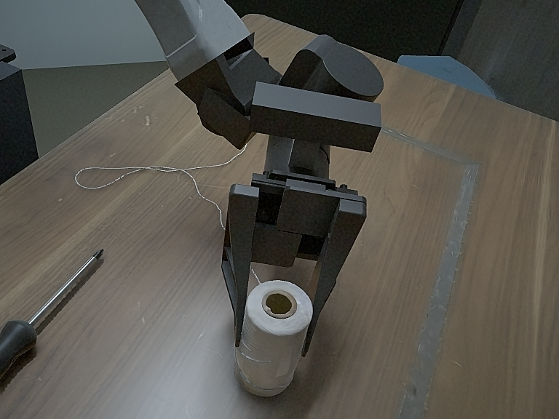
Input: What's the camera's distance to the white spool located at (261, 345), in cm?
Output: about 37.8 cm
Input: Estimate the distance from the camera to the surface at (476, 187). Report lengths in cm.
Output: about 69.3 cm
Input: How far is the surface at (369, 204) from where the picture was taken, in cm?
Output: about 63.2 cm
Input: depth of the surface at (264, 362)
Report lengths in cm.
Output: about 38.9 cm
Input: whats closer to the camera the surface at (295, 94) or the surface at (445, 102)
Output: the surface at (295, 94)
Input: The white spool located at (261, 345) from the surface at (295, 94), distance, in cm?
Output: about 18.1 cm
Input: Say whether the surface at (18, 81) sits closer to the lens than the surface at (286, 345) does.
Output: no
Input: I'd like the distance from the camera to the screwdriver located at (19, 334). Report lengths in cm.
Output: about 41.0 cm
